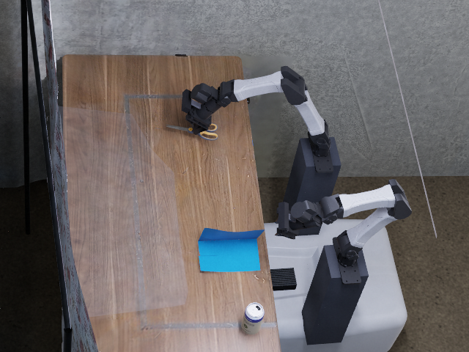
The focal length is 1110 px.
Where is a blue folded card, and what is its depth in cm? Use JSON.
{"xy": [228, 258], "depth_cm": 396.9}
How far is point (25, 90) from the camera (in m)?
4.16
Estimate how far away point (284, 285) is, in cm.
450.2
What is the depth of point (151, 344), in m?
3.73
